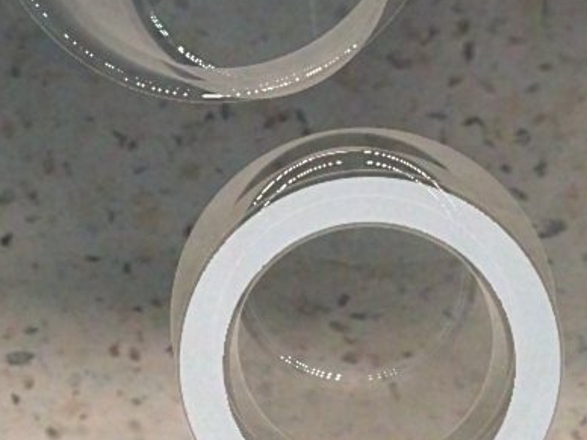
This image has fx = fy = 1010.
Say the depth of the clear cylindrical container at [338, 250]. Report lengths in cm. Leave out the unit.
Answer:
16.0
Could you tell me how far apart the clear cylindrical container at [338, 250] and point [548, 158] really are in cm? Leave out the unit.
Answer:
3.7
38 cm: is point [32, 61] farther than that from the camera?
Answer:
No
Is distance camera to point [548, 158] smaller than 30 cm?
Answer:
Yes
